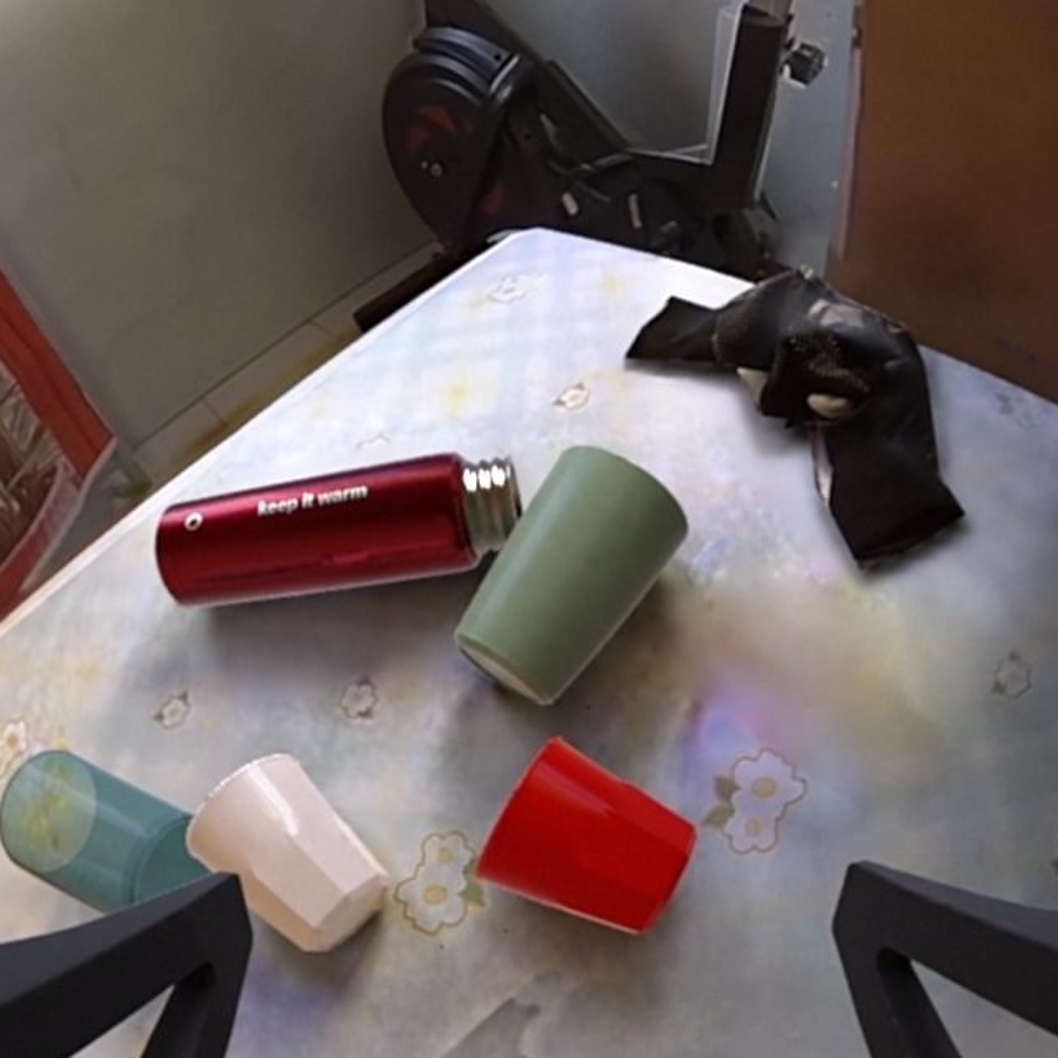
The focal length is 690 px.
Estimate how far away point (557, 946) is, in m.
0.235
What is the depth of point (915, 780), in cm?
24.5
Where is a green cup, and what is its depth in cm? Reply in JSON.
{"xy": [627, 529], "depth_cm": 28.8}
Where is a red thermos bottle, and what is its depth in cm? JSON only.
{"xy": [266, 538], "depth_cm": 33.2}
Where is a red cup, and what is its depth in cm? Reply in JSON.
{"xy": [612, 826], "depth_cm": 21.6}
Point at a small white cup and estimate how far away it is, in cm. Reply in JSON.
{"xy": [252, 834], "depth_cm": 23.0}
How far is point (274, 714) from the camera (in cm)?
32.9
